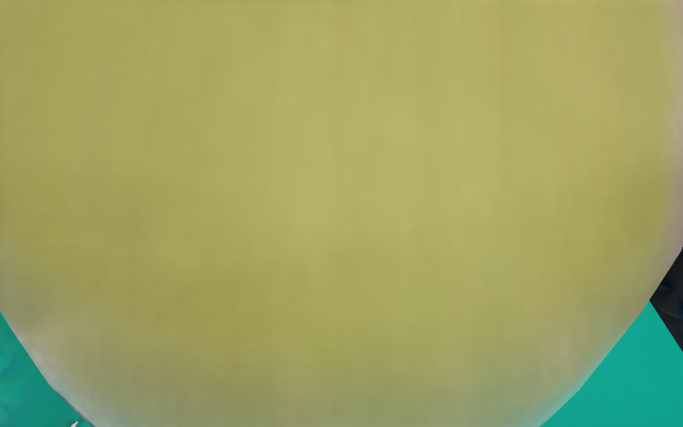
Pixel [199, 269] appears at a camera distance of 4cm.
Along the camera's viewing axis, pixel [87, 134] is 4cm out.
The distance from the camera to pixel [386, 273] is 4cm.
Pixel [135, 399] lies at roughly 5cm from the camera.
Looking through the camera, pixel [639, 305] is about 5cm away.
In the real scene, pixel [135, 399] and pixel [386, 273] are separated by 2cm, point to point.
